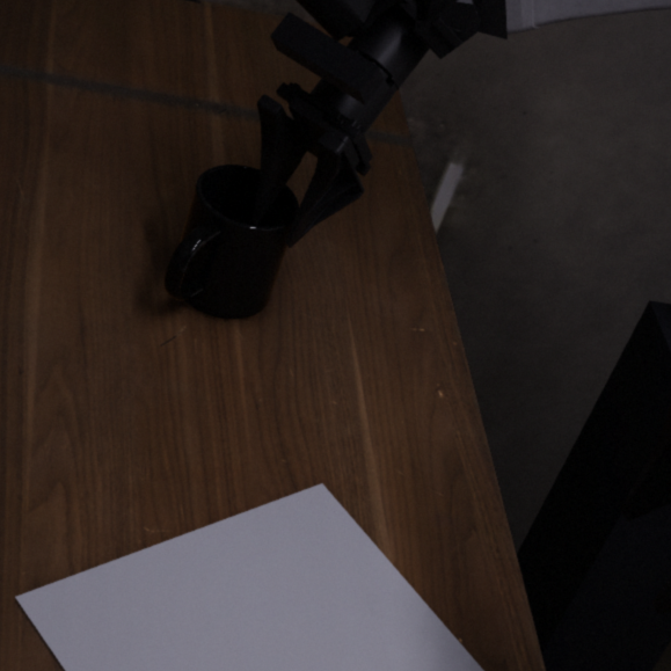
The point at (658, 385) appears at a camera distance of 1.58 metres.
When the white paper located at (166, 659) and the point at (228, 248) are compared by distance to the camera, the closer is the white paper located at (166, 659).
Between the point at (109, 535) and the point at (118, 245), the lens is nearest to the point at (109, 535).
In camera coordinates, the point at (22, 498) has a depth of 1.18 metres.
Straight-line distance, the white paper located at (166, 659) to the point at (109, 535): 0.12 metres.
Between the point at (206, 369) and the point at (457, 204), the object deeper in the scene is the point at (457, 204).
The actual distance between the point at (206, 369) and the point at (228, 248) is close to 0.10 metres.
